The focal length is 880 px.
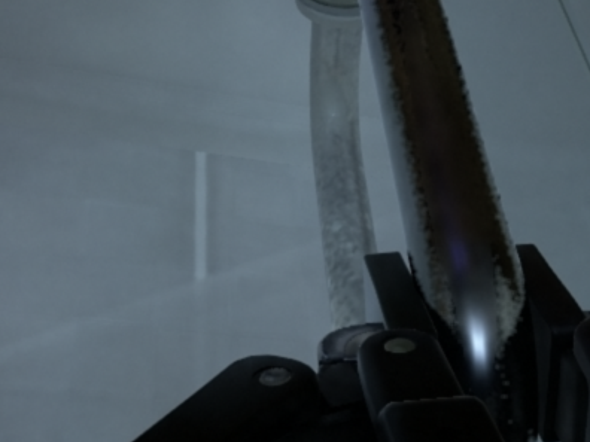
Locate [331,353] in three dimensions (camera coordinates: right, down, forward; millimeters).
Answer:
(6, 20, 134)

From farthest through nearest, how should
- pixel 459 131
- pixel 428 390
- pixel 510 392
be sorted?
pixel 459 131 > pixel 510 392 > pixel 428 390

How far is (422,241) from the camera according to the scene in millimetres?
149

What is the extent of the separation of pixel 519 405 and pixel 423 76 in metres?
0.068

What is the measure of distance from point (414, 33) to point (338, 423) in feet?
0.305

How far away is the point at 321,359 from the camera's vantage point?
0.439 ft

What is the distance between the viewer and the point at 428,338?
0.126m

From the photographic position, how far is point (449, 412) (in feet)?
0.325

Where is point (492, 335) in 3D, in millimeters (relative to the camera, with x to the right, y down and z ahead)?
(31, 18, 136)

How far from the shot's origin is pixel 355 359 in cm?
13.4

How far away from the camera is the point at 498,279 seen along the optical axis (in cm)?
14.0

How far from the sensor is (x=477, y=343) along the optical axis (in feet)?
0.447

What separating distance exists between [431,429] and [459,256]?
5.1 cm

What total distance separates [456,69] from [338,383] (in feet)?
0.258

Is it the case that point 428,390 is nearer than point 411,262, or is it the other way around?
point 428,390

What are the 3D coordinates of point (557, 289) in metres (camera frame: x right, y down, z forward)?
(0.044, 0.011, 0.146)

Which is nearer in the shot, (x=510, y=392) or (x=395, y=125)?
(x=510, y=392)

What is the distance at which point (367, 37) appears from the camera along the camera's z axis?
0.194 metres

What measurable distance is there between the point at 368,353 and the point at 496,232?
0.038 meters

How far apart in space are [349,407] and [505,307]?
3.4 centimetres

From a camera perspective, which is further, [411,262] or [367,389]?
[411,262]

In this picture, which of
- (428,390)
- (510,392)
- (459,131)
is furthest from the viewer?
(459,131)

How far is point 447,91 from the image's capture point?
17.0 centimetres
